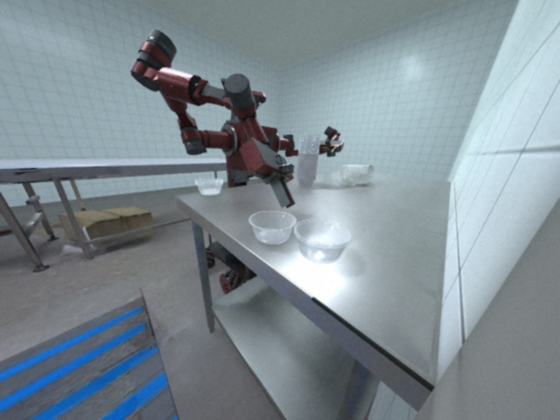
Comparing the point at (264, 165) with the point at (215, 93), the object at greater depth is the point at (215, 93).
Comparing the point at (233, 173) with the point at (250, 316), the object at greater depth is the point at (233, 173).
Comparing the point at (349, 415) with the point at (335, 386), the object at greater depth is the point at (335, 386).
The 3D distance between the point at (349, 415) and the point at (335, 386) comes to 42 cm.
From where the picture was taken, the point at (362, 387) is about 25 cm away.
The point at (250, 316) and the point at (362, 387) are 68 cm apart.
